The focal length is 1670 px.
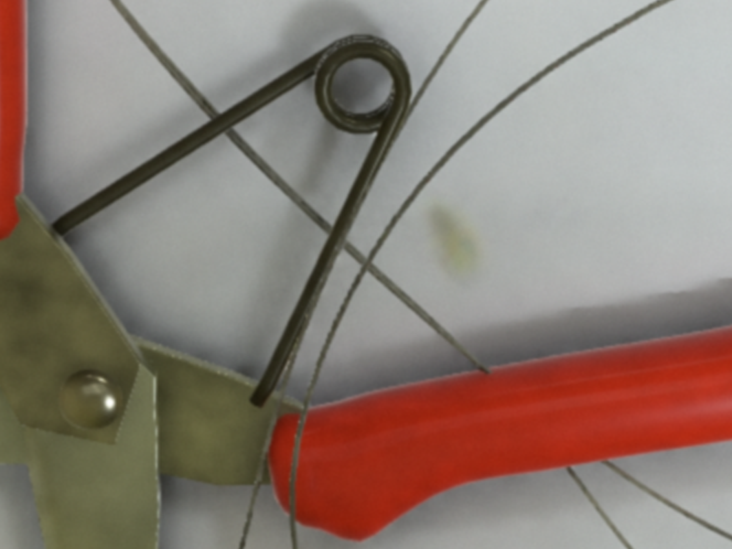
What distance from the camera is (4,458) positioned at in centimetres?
22.4

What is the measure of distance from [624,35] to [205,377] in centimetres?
7.0

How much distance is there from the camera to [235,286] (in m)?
0.223

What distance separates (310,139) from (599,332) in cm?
4.8

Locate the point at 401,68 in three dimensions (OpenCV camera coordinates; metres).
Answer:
(0.004, -0.025, 0.206)

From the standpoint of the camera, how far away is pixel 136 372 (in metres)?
0.218

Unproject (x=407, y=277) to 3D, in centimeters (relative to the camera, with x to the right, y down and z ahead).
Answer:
(0.6, 0.0, 22.4)

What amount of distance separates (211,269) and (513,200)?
0.041m

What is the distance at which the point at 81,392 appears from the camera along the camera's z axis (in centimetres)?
21.7

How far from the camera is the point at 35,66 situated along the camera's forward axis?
0.212 m

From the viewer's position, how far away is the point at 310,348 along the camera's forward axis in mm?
227

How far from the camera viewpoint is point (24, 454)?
22.4cm

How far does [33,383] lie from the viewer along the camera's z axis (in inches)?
8.58

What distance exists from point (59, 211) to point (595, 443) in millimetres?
77

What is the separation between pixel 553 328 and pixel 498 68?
0.037 m

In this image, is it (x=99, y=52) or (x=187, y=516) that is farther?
(x=187, y=516)

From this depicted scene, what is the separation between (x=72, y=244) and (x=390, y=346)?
1.78 inches

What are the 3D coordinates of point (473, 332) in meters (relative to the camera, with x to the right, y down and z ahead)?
(0.015, 0.008, 0.228)

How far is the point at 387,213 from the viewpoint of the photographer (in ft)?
0.726
